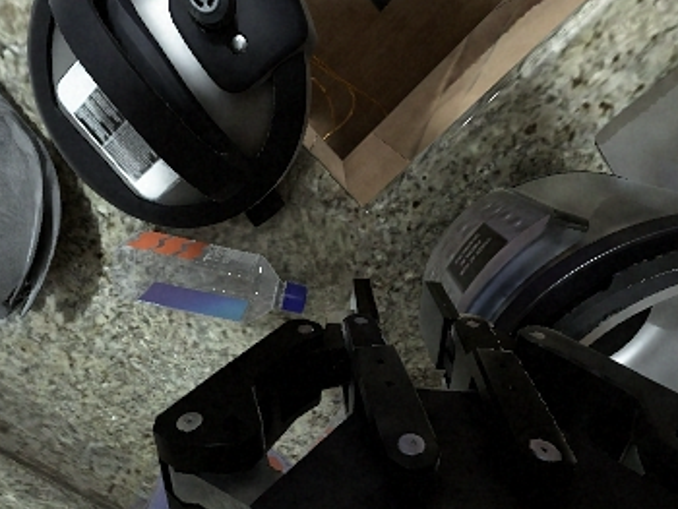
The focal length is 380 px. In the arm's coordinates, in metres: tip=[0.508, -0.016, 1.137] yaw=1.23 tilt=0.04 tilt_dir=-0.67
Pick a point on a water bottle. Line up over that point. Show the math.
Water bottle: pixel (148, 266)
Going straight down, the gripper lands at: (343, 133)
Gap right in the picture ≈ -0.198 m
Gap up in the picture ≈ -0.061 m
Picture right, in the arm's axes = (cos(yaw), sin(yaw)) = (cos(1.23), sin(1.23)) = (0.334, 0.942)
Picture up, in the arm's axes = (-sin(yaw), cos(yaw)) = (-0.942, 0.334)
Move = gap right × picture right + gap up × picture up = -0.198 × (0.334, 0.942) + (-0.061) × (-0.942, 0.334) = (-0.009, -0.207) m
New position = tip + move = (0.508, -0.016) + (-0.009, -0.207) = (0.499, -0.223) m
Length of the move = √((-0.009)² + (-0.207)²) = 0.207 m
Already lined up (within 0.02 m)? 0.207 ≥ 0.02, so no
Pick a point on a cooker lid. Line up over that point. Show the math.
Cooker lid: pixel (177, 68)
Going straight down, the gripper lands at: (343, 133)
Gap right in the picture ≈ -0.148 m
Gap up in the picture ≈ 0.100 m
Picture right, in the arm's axes = (cos(yaw), sin(yaw)) = (cos(1.23), sin(1.23)) = (0.334, 0.942)
Picture up, in the arm's axes = (-sin(yaw), cos(yaw)) = (-0.942, 0.334)
Move = gap right × picture right + gap up × picture up = -0.148 × (0.334, 0.942) + 0.100 × (-0.942, 0.334) = (-0.144, -0.106) m
New position = tip + move = (0.508, -0.016) + (-0.144, -0.106) = (0.364, -0.122) m
Length of the move = √((-0.144)² + (-0.106)²) = 0.179 m
Already lined up (within 0.02 m)? 0.179 ≥ 0.02, so no
